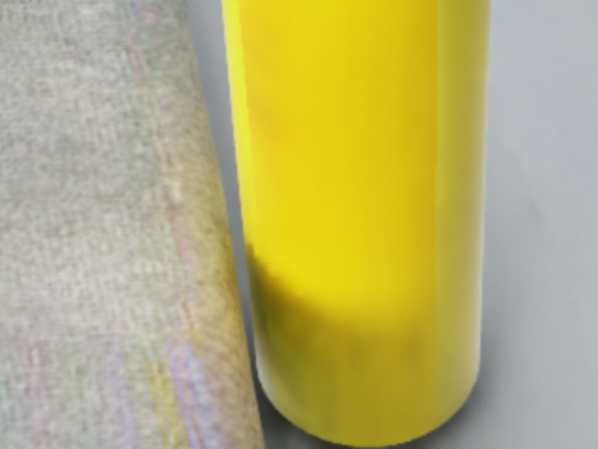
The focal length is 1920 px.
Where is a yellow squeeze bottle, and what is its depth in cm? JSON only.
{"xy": [318, 34], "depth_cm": 30.2}
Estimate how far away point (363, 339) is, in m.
0.35
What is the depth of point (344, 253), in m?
0.34
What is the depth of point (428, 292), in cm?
35.1
